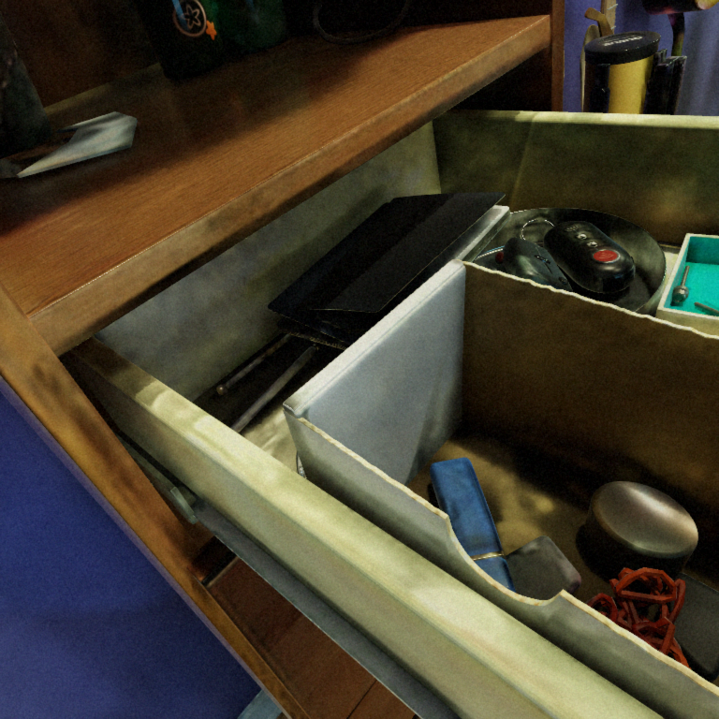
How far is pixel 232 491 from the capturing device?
0.189 metres

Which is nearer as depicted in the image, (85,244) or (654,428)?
(654,428)

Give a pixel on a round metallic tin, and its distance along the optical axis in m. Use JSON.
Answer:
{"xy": [663, 525], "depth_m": 0.174}

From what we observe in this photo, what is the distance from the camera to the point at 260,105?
0.311 meters

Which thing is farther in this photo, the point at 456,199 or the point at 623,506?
the point at 456,199

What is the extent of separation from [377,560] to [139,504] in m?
0.125

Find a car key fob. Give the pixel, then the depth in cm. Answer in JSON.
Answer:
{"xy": [617, 271], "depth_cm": 29.4}

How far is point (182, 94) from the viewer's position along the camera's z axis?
38.6 centimetres

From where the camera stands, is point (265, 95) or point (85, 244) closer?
point (85, 244)

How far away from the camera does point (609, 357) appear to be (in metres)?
0.171

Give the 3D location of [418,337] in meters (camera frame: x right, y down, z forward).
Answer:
(0.020, -0.007, 0.184)

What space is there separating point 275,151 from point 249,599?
0.703 feet

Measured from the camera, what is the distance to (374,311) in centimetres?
25.6

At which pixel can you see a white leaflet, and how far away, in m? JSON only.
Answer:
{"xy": [94, 143], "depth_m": 0.311}

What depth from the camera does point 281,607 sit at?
289 millimetres

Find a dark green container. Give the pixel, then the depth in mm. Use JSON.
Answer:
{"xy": [189, 36], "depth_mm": 402}

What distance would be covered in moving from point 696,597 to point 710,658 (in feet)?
0.058

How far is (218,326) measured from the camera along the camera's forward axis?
31.1 centimetres

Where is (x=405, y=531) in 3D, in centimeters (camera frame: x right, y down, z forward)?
(1.2, 4.6, 14.5)

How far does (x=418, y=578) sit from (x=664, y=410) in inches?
3.79

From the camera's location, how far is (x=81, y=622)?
694 millimetres
